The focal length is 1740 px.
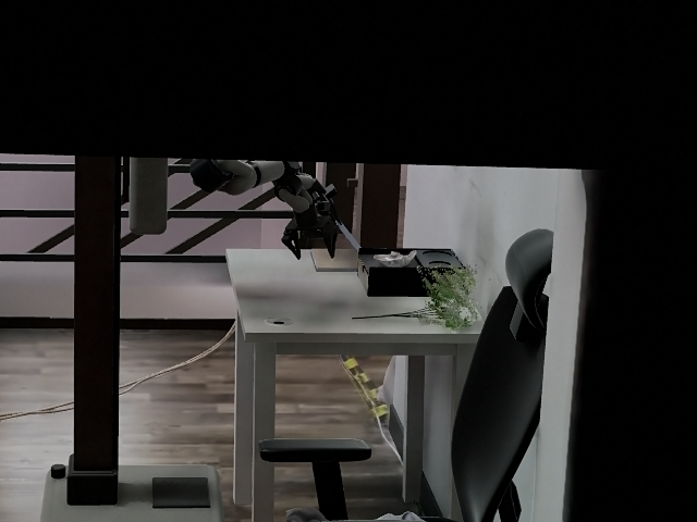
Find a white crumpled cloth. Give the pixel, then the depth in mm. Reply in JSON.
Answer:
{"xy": [403, 260], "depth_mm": 4548}

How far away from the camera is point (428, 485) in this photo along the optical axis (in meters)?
5.016

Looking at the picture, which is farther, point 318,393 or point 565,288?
point 318,393

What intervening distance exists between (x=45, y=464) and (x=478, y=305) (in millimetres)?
1613

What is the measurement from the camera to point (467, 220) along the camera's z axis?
454.9 cm

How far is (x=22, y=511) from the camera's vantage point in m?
4.931

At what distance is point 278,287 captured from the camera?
4535 millimetres

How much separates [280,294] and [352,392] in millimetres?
1639

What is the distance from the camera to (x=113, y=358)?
174.85 inches

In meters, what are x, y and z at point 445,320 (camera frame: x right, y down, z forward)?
(0.241, 0.147, 4.312)

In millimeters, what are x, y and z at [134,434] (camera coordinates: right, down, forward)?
(-684, 555, 5566)

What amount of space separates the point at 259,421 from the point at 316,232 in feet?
1.593

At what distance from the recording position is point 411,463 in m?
5.085

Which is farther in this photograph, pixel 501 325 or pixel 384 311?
pixel 384 311

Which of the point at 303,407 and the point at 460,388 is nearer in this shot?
the point at 460,388

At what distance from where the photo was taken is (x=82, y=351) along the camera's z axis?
4418 mm

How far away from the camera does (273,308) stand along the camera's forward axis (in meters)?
4.348

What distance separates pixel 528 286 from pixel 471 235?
1180 mm
